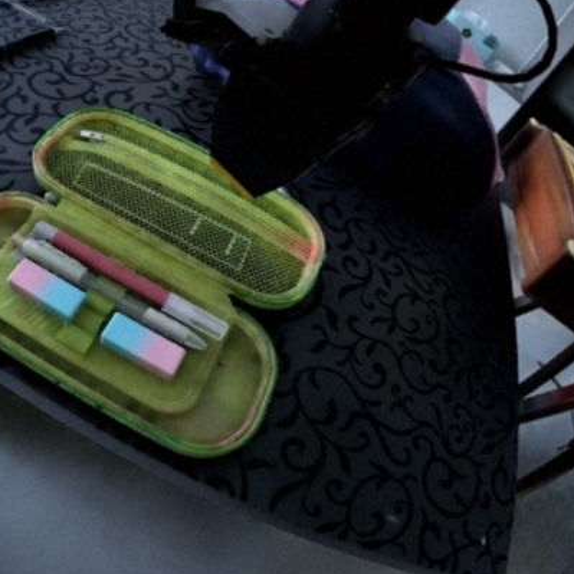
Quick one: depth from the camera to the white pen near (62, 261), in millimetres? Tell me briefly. 239mm from the camera.
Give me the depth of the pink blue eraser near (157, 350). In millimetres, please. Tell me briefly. Roughly 237mm from the viewpoint.
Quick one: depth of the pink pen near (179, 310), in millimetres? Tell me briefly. About 256mm from the camera.
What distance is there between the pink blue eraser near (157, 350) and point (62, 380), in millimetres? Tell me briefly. About 57mm, straight-line.
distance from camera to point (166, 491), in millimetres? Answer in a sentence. The depth is 597mm.
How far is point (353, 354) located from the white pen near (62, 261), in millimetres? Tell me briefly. 222mm or so.
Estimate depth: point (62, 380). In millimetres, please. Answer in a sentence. Point (62, 380) sits about 204mm away.
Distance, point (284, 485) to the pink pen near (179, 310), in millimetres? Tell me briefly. About 129mm.
